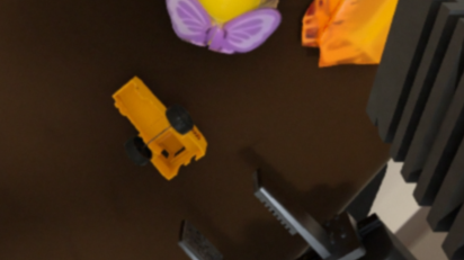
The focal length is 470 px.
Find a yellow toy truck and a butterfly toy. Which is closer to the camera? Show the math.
Yellow toy truck: at (163, 126), depth ≈ 31.3 cm
Butterfly toy: at (241, 18), depth ≈ 24.8 cm
Compare the depths: 24.8 < 31.3
Answer: butterfly toy
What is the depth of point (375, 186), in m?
0.80
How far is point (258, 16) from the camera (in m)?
0.25
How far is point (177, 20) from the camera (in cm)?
26.2
